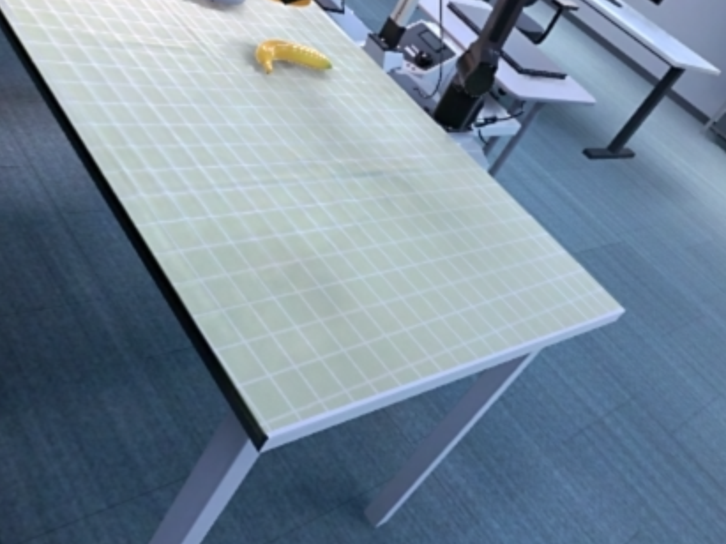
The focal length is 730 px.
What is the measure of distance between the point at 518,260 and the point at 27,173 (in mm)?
1385

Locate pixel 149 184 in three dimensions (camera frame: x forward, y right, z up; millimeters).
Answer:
(899, -266, 109)

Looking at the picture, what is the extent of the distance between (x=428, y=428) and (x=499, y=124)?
32.78 inches

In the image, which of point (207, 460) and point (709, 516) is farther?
point (709, 516)

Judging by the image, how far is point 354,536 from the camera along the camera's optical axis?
160.6 cm

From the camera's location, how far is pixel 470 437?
2021mm

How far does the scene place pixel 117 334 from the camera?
169.1 centimetres

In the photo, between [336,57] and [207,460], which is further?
[336,57]

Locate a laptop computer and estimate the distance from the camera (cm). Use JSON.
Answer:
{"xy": [518, 59], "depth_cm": 189.3}

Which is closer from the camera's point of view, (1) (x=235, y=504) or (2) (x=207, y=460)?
(2) (x=207, y=460)

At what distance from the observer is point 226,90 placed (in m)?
1.18

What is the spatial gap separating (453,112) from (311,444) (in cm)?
83.3

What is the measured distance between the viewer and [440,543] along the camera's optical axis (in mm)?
1705

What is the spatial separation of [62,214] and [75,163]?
0.786ft

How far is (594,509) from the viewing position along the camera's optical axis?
204.8 centimetres

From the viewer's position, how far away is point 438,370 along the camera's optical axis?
2.972ft

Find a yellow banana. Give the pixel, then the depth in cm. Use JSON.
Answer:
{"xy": [295, 55], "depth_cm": 136.1}

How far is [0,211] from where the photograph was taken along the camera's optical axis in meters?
1.79

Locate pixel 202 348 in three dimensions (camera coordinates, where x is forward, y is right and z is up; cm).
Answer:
(76.8, -16.9, -8.0)
